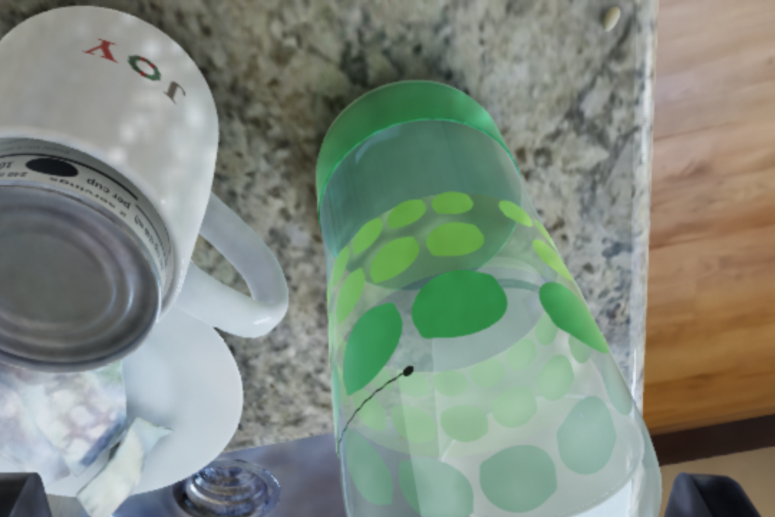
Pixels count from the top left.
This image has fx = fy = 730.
Input: Report the horizontal and vertical correction that brings the gripper in line with the white container near column 148, row 119. Give it in centimetres.
Output: left: 6.4 centimetres / up: 1.1 centimetres
Input: How far is the fingertip position from the green bottle near column 482, row 425? Give it in centimetres.
Output: around 5.5 centimetres
Input: Should the end effector go left or right so it's aligned with the spot at pixel column 53, row 385?
Output: left
Input: Determine the left-right offset of the spot at pixel column 178, row 170 from the fingertips. Give it in centimetres.
Output: left: 5.5 centimetres
